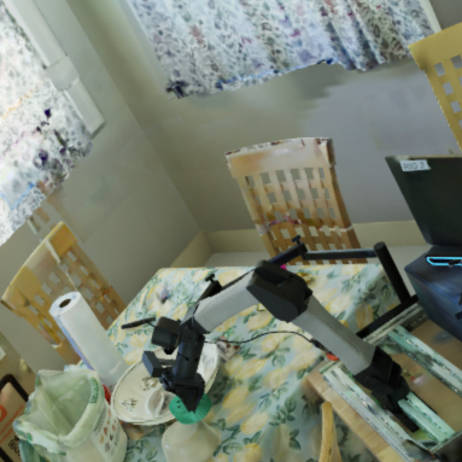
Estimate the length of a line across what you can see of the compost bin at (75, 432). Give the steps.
Real size ≈ 27.5 cm
Opposite edges: (18, 444), (116, 418)
Apparent size = √((116 − 18)² + (444 − 418)²) = 101 px
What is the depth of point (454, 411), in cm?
246.5
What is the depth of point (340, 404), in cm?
268.8
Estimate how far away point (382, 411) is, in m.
2.525
